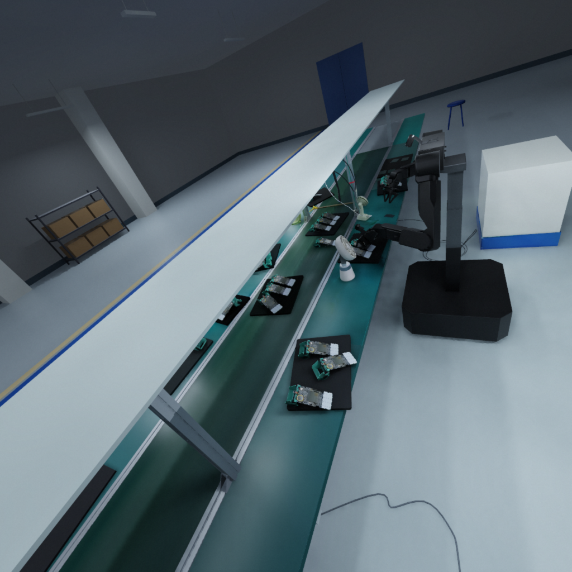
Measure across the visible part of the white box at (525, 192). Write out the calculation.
Physical span ≈ 79.5 cm
Edge pixels: (522, 142), (528, 233)
Span in pixels = sqrt((528 - 522)^2 + (233 - 142)^2) = 91 px
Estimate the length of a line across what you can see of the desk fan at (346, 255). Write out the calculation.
Physical span ≈ 25.2 cm
Edge pixels: (343, 236), (350, 280)
Span in pixels = sqrt((350 - 343)^2 + (280 - 236)^2) = 45 px
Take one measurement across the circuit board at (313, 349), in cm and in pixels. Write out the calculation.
Physical span ≈ 17.5 cm
Edge pixels: (299, 349), (338, 349)
Span in pixels = 338 - 299 = 39 px
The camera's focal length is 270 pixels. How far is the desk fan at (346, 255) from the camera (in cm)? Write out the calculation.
Depth = focal length * physical span / span in pixels = 270 * 25.2 / 45 = 151.2 cm
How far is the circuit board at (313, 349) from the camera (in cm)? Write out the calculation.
Depth = focal length * physical span / span in pixels = 270 * 17.5 / 39 = 121.2 cm
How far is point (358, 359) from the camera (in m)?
1.141
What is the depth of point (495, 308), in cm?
165.5
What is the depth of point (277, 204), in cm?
139.5
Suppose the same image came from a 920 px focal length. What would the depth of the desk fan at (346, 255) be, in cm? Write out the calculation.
Depth = focal length * physical span / span in pixels = 920 * 25.2 / 45 = 515.2 cm
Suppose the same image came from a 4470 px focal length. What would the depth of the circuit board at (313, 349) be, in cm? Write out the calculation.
Depth = focal length * physical span / span in pixels = 4470 * 17.5 / 39 = 2005.8 cm
